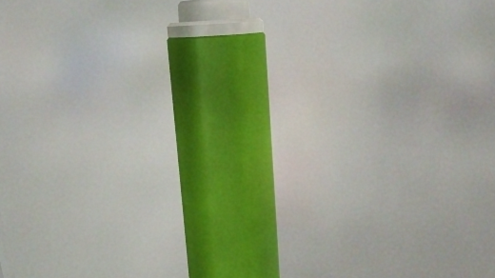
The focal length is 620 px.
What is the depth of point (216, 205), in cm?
9.2
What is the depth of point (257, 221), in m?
0.09
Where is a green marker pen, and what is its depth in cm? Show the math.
Location: (215, 155)
Edge pixels: (181, 192), (274, 186)
Span in pixels = √((274 - 181)² + (192 - 186)²) = 93 px
Physical span ≈ 1.4 cm
Distance from the camera = focal length × physical span / span in pixels = 620 × 1.4 / 93 = 9.3 cm
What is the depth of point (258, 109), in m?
0.09
